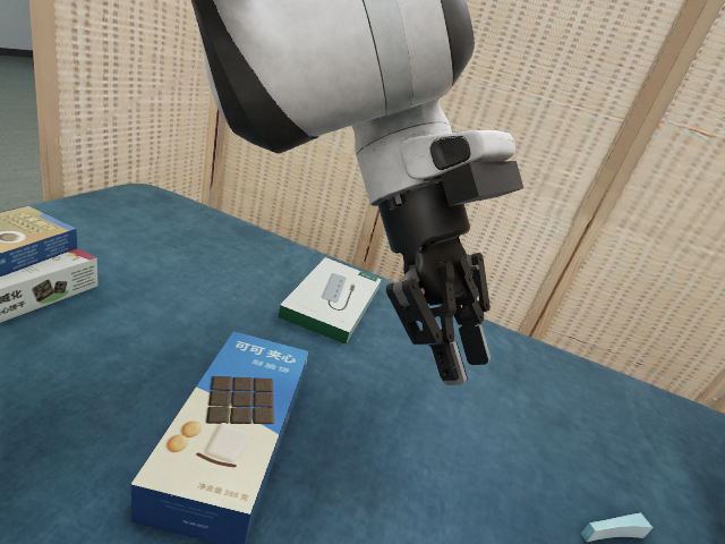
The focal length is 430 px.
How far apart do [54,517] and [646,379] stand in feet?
4.108

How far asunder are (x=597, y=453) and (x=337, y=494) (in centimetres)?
36.1

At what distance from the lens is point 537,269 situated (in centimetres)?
107.5

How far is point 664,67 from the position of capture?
83.5 centimetres

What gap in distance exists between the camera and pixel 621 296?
1.032m

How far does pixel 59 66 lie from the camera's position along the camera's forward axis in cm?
73.7

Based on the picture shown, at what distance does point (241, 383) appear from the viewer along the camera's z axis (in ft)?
1.459

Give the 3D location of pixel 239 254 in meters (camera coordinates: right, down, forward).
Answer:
(-0.223, -0.032, 0.780)

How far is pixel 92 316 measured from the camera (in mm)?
547

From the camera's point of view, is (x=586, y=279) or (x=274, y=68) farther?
(x=586, y=279)

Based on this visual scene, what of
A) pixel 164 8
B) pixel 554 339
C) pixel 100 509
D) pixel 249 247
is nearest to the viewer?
pixel 100 509

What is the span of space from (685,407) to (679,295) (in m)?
0.399

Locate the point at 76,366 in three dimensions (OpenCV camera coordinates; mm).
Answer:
(-316, 104, 474)

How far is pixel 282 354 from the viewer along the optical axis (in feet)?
1.639

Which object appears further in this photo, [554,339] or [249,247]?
[554,339]

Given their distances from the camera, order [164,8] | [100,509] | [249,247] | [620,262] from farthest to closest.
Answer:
[620,262], [164,8], [249,247], [100,509]

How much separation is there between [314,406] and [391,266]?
29.62 inches

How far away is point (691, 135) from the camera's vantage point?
86.4 cm

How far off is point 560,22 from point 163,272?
0.910 meters

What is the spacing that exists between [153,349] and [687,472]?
27.97 inches

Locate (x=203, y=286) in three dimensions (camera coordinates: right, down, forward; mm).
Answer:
(-247, 22, 666)

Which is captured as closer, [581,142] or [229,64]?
[229,64]

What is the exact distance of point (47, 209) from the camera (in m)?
0.750
